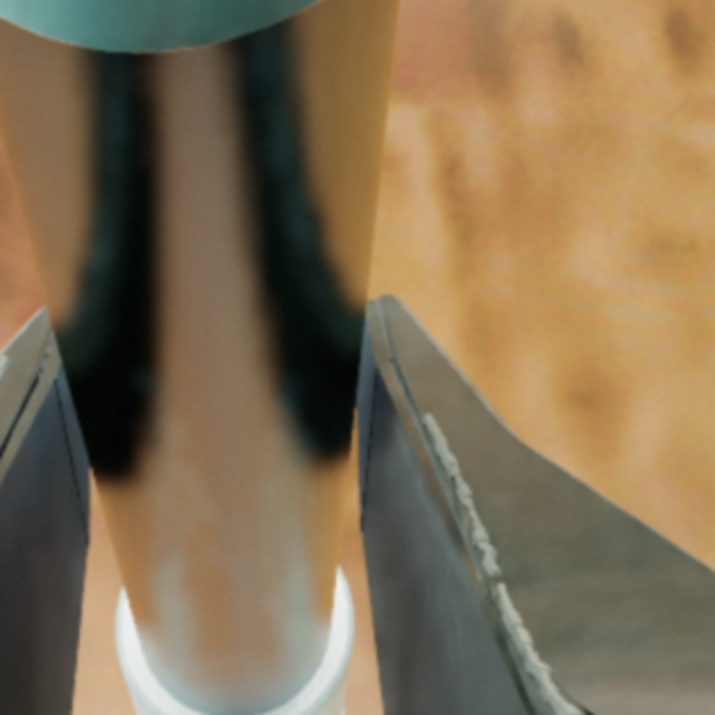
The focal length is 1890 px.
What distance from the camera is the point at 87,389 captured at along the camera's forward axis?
4.95 inches

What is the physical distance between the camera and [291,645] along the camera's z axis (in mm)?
188

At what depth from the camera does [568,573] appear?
0.093m

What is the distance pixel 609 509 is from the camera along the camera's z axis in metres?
0.102

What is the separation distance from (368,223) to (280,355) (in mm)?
10

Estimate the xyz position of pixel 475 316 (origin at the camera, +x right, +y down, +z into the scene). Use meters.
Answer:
(0.071, -0.025, 1.135)

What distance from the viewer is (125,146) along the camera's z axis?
87 millimetres

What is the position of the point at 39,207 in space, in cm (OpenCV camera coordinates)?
(-1.7, -0.8, 10.1)

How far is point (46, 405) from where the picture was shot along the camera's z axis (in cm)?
12.6

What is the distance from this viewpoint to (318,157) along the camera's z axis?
0.306 ft

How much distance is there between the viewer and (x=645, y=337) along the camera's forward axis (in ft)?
3.699

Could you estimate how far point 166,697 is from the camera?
212 mm

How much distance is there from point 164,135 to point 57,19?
0.48 inches

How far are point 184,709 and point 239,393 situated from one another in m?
0.101

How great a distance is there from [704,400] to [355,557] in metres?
0.225

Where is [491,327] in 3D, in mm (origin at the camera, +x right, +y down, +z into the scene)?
(80, -18, 1131)

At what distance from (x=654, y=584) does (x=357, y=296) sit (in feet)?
0.111
